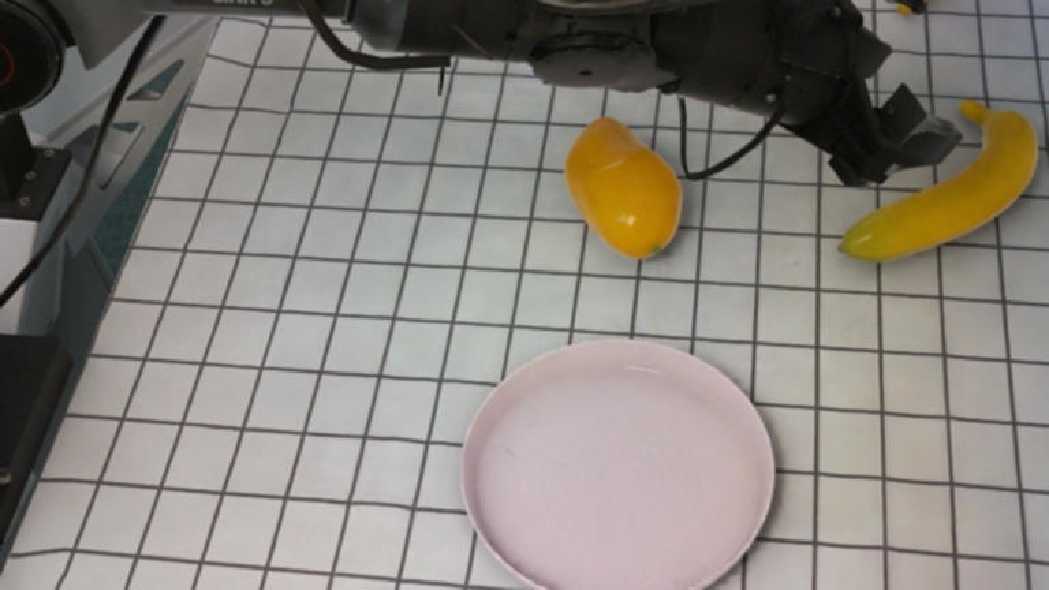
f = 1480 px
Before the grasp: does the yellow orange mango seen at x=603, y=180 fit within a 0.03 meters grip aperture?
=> no
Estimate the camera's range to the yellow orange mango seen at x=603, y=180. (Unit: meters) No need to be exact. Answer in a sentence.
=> Its depth is about 0.97 meters.
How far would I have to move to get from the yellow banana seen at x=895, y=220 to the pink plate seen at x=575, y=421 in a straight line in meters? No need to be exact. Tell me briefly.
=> Somewhere around 0.25 meters.
